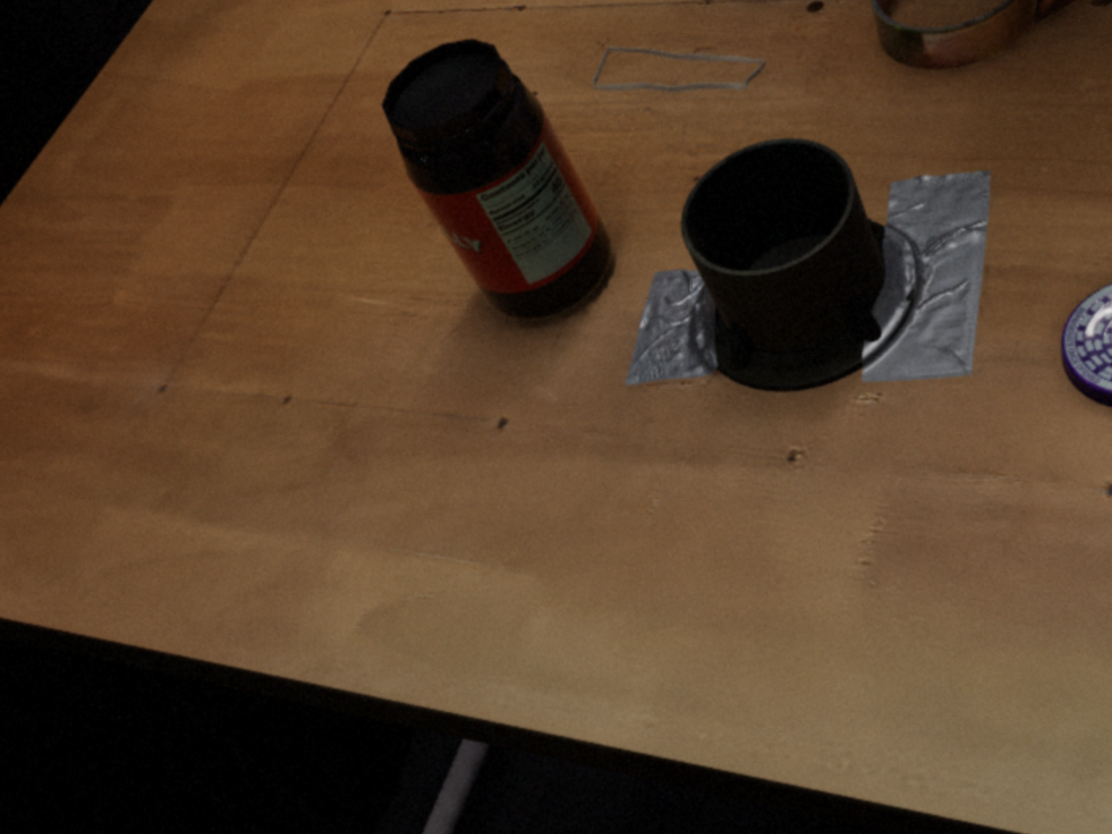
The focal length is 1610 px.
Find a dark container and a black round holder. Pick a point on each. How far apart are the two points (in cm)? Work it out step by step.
Dark container: at (484, 133), depth ~ 72.6 cm
Black round holder: at (772, 257), depth ~ 78.0 cm
Difference in the image plane ~ 14.2 cm
Depth difference = 78.0 - 72.6 = 5.4 cm
Distance = sqrt(difference in the image plane**2 + depth difference**2) = sqrt(14.2**2 + 5.4**2) = 15.2 cm
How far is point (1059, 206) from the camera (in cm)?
74.3
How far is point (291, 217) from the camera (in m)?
0.935
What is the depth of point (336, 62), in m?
1.018
